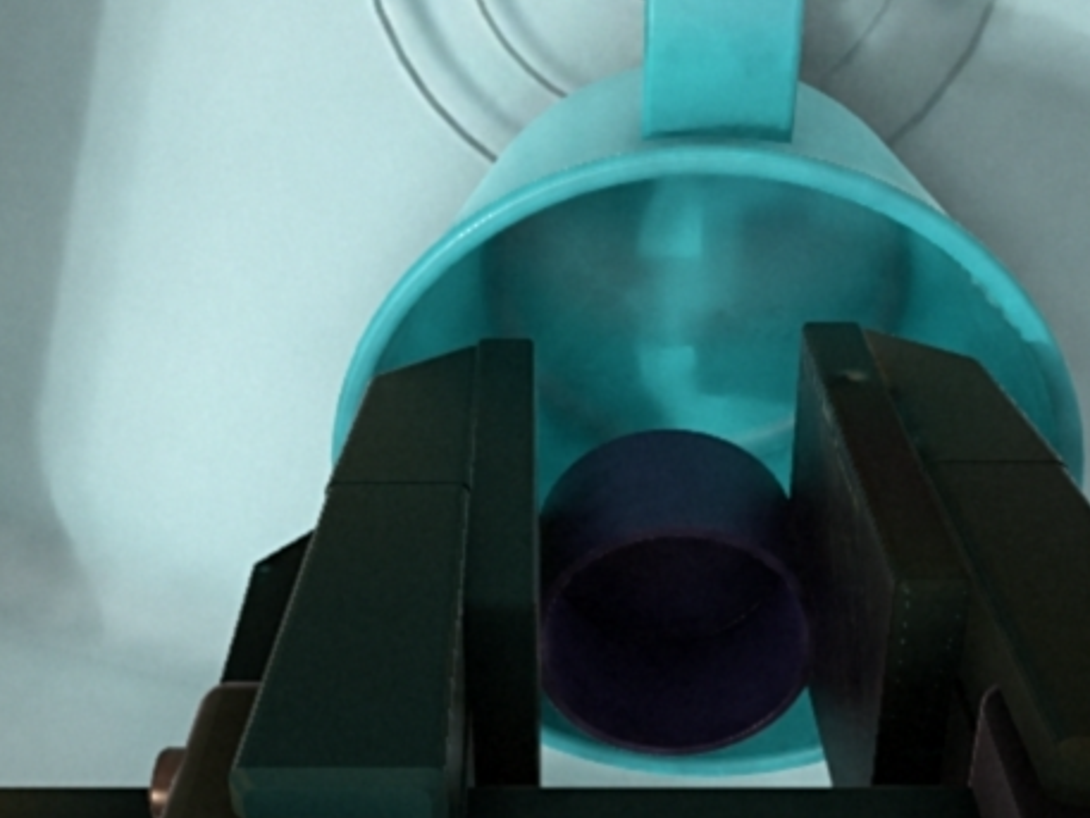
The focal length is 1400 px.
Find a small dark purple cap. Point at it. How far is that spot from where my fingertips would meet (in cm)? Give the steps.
Where the fingertips would meet: at (667, 459), depth ≈ 11.6 cm
Small dark purple cap: at (692, 657), depth ≈ 11.9 cm
Ahead = object depth − fingertip depth = 11.9 − 11.6 = 0.3 cm
Right of the fingertips ≈ 0.2 cm
Down from the fingertips ≈ 1.7 cm
Distance = √(ahead² + right² + down²) = √(0.3² + 0.2² + 1.7²) = 1.7 cm
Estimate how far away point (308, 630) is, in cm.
7.7
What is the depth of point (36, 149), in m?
0.154
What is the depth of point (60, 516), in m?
0.176
